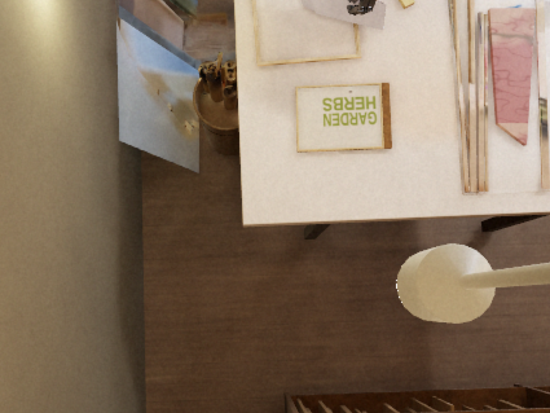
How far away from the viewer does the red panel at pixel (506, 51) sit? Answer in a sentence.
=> The camera is 2.22 meters from the red panel at pixel (506, 51).
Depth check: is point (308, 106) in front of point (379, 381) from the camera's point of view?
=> yes
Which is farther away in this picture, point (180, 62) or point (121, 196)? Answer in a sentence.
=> Point (180, 62) is further away.
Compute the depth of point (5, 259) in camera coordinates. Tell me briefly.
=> About 1.22 meters from the camera.
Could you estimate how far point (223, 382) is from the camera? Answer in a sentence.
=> Its depth is about 2.86 meters.
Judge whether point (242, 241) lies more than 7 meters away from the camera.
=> no
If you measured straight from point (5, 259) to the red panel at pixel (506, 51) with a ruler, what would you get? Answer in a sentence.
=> The distance is about 1.95 meters.
